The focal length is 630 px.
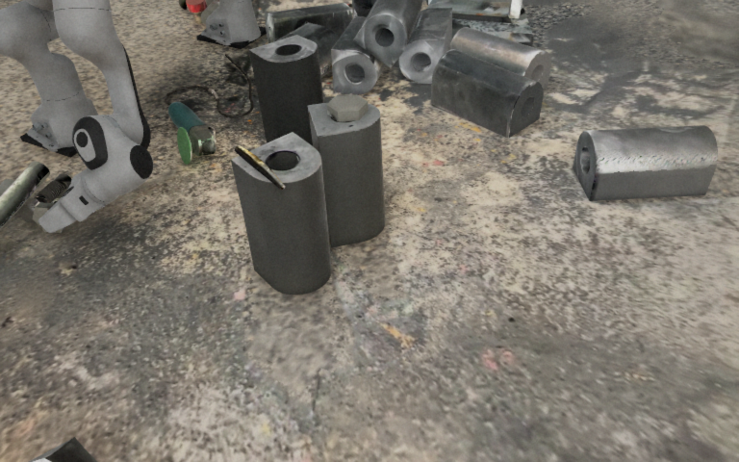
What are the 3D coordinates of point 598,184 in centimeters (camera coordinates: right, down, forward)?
(53.8, -10.9, 147.9)

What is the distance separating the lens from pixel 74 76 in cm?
169.3

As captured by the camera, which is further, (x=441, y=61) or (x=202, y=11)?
(x=202, y=11)

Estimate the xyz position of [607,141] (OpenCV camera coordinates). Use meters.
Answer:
(0.550, -0.206, 1.458)

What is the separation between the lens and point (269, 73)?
1.527 meters

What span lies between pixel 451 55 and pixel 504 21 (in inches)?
22.21

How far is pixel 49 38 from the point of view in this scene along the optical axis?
5.269ft

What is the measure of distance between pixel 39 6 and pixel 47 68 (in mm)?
182

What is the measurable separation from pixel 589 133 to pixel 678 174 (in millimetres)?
227

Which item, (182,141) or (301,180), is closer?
(301,180)

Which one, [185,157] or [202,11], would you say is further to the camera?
[202,11]

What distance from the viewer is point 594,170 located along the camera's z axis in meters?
1.466

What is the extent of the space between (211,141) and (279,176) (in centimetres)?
63.2

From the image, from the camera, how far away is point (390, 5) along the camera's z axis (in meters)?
1.883

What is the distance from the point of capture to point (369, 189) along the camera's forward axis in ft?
4.422

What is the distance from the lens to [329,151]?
1.256 m

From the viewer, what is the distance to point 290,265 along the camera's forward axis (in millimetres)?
1254
